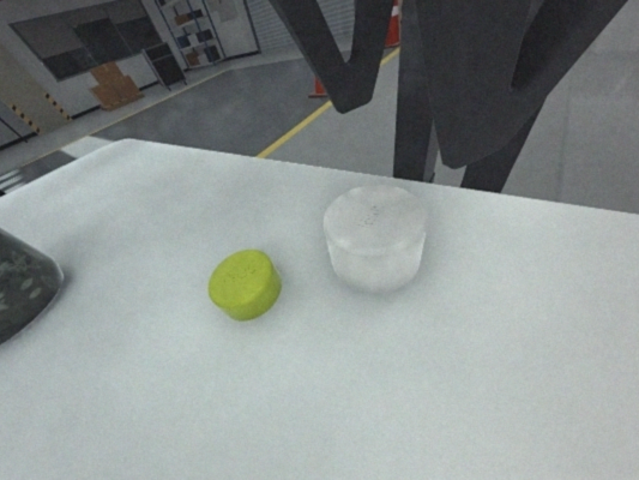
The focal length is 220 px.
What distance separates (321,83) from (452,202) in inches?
3.30

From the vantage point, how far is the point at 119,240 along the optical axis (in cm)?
15.1

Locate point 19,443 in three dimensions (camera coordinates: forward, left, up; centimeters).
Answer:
(7.5, 11.2, -7.5)

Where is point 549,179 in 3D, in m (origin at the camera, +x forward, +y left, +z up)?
(1.157, -1.089, 0.291)

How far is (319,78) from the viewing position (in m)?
0.079

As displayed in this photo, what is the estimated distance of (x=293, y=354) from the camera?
81mm

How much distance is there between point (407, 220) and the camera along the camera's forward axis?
0.080 m

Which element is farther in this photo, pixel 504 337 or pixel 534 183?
pixel 534 183

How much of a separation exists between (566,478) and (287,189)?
6.11 inches

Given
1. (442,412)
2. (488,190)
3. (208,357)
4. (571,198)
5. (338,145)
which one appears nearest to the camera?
(442,412)

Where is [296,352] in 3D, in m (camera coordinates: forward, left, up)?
(0.081, 0.009, -0.041)

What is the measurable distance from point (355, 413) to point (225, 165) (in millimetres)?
205

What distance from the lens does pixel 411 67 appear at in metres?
0.259

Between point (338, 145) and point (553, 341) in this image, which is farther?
point (338, 145)

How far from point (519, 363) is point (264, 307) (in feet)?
0.278

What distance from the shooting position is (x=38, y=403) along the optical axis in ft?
0.273

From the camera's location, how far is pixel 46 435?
2.96 inches

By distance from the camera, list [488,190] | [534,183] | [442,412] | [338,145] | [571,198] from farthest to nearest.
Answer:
[338,145] > [534,183] > [571,198] > [488,190] > [442,412]

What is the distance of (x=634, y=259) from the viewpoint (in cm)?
8.4

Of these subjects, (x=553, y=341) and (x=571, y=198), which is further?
(x=571, y=198)

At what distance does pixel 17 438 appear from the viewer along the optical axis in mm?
76

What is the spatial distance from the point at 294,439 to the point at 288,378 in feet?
0.052

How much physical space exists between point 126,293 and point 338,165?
162.2 cm
